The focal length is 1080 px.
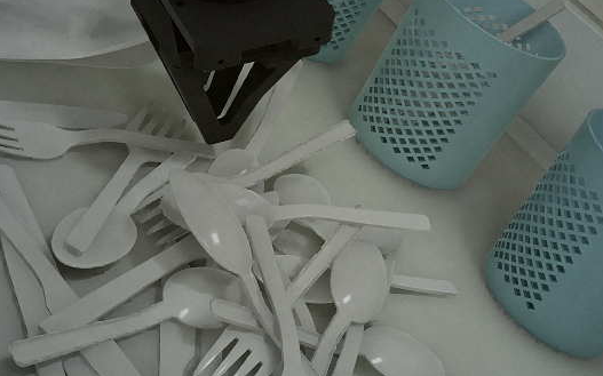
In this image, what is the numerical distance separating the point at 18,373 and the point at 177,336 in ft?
0.241

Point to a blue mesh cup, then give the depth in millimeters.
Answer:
(445, 144), 625 millimeters

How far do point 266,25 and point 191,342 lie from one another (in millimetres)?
135

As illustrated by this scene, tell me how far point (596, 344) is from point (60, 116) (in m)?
0.304

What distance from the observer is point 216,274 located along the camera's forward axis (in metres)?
0.471

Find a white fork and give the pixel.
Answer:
(52, 142)

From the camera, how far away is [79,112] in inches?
20.91

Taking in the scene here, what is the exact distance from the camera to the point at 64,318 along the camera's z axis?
412 millimetres

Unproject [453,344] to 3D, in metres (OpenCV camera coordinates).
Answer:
(0.076, 0.078, 0.539)

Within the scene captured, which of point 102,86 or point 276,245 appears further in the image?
point 102,86

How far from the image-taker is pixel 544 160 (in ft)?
2.499

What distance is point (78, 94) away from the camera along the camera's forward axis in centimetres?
54.8

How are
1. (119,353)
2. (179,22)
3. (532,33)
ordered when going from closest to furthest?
(119,353) → (179,22) → (532,33)

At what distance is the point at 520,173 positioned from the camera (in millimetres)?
731

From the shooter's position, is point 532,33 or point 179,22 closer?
point 179,22

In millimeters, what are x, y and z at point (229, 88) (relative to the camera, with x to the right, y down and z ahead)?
(-37, -50, 544)

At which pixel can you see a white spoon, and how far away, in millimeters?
(221, 247), 440 millimeters

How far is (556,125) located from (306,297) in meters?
0.324

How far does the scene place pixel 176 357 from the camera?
43.3 centimetres

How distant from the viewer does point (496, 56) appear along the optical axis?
0.590 meters
